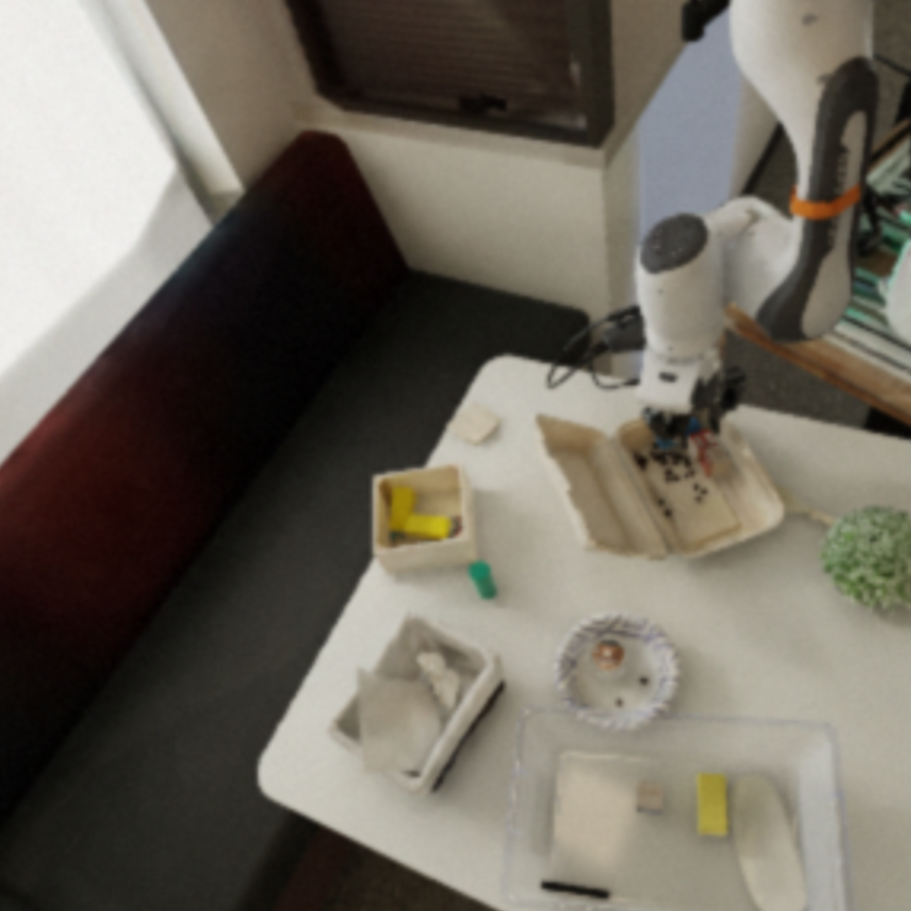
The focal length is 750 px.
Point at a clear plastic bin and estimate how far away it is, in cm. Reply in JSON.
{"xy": [651, 877], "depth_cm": 81.9}
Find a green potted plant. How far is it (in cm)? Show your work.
Position in the image: (887, 552)
Opposite edges: (864, 604), (896, 510)
Span in pixels = sqrt((896 - 864)**2 + (604 - 510)**2) = 99 px
Real span ~ 11.5 cm
Depth = focal length * real span / span in pixels = 750 * 11.5 / 99 = 87.1 cm
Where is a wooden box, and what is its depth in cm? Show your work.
Position in the image: (460, 549)
Opposite edges: (414, 468), (430, 569)
Span in pixels = sqrt((430 - 414)**2 + (569 - 468)**2) = 102 px
Real span ~ 15.2 cm
Depth = focal length * real span / span in pixels = 750 * 15.2 / 102 = 111.8 cm
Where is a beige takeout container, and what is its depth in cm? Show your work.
Position in the image: (600, 501)
Opposite edges: (557, 488), (773, 484)
Span in pixels = sqrt((773 - 557)**2 + (488 - 484)**2) = 216 px
Real span ~ 29.4 cm
Depth = focal length * real span / span in pixels = 750 * 29.4 / 216 = 102.1 cm
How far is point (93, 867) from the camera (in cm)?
119.6
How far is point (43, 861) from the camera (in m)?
1.22
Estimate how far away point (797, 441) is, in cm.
106.2
